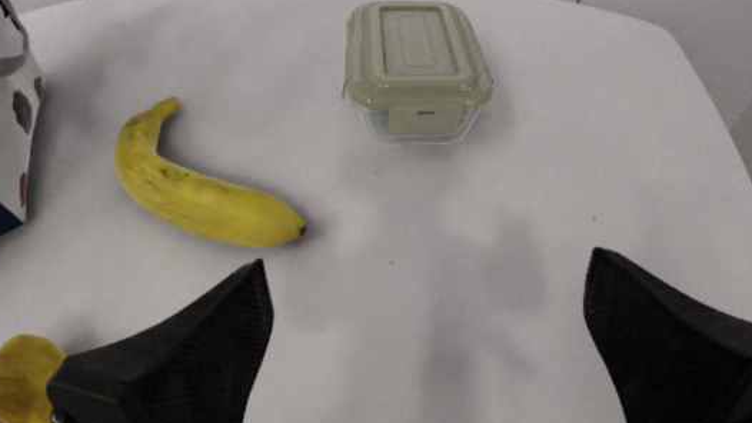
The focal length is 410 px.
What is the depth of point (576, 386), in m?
0.212
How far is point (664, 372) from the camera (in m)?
0.073
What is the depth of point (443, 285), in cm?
24.7
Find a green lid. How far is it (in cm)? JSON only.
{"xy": [413, 75], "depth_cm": 26.2}
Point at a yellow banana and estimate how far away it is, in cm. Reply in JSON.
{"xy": [185, 205], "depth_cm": 22.8}
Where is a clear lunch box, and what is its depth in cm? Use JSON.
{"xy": [376, 125], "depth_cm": 27.8}
